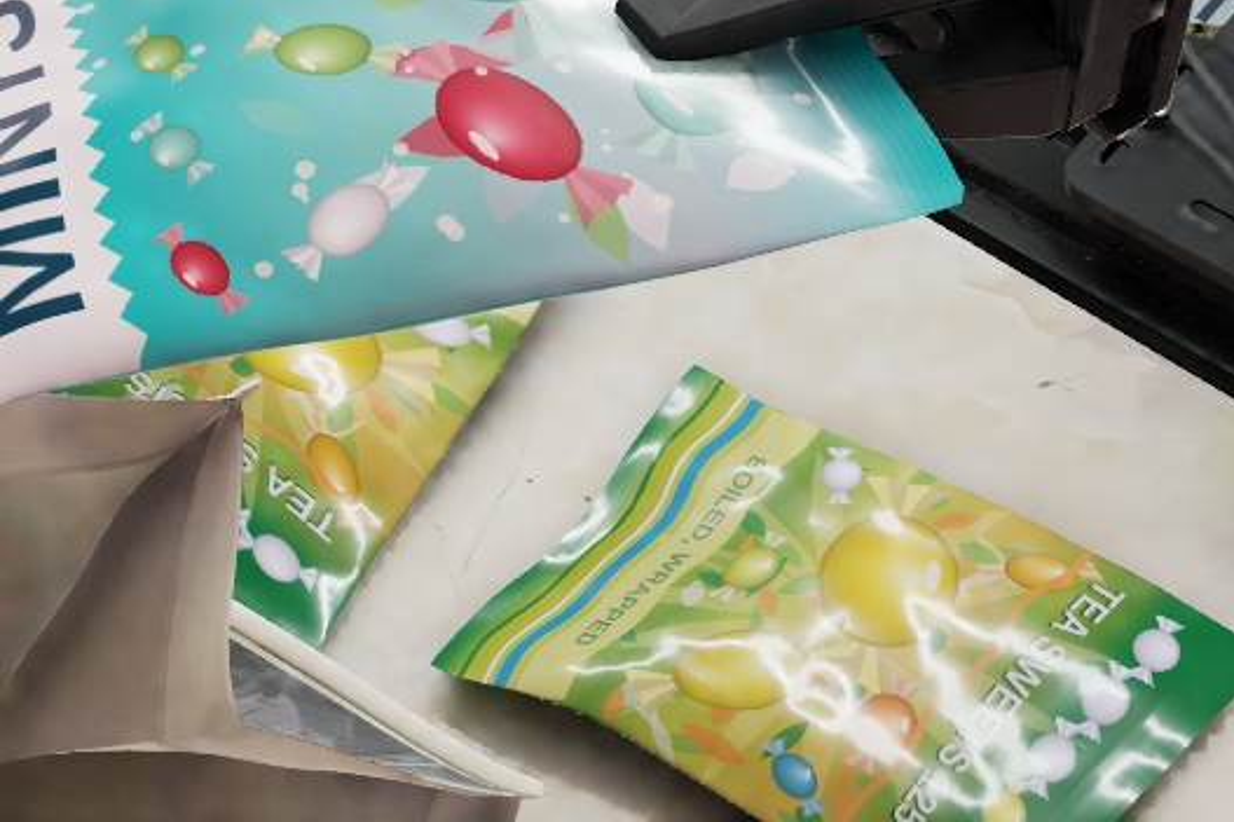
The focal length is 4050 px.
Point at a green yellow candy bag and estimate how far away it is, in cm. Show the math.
Pixel: (752, 521)
Edge pixels: (578, 521), (1146, 787)
Size in the image = √((1146 - 578)² + (787 - 521)²) = 627 px
Real size ≈ 17.3 cm
Distance from the camera = focal length · real size / size in the image = 4050 · 17.3 / 627 = 111.7 cm
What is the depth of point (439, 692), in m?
1.083
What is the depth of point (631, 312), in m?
1.157
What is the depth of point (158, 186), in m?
0.651
